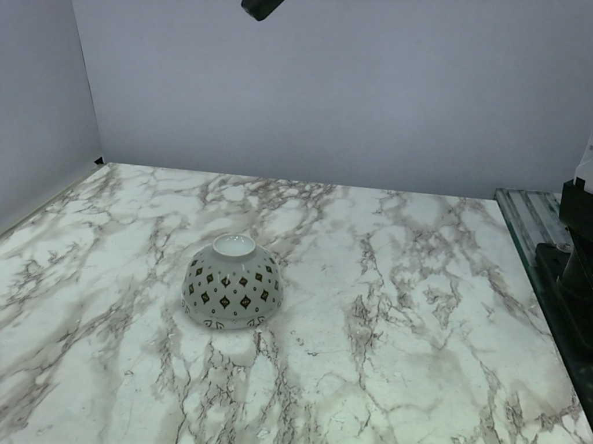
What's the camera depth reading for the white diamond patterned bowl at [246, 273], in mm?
482 mm
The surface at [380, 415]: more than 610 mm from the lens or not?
No
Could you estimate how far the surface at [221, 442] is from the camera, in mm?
375 mm
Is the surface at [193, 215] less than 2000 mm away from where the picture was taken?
Yes
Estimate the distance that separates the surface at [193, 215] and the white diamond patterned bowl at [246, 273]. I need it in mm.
247 mm
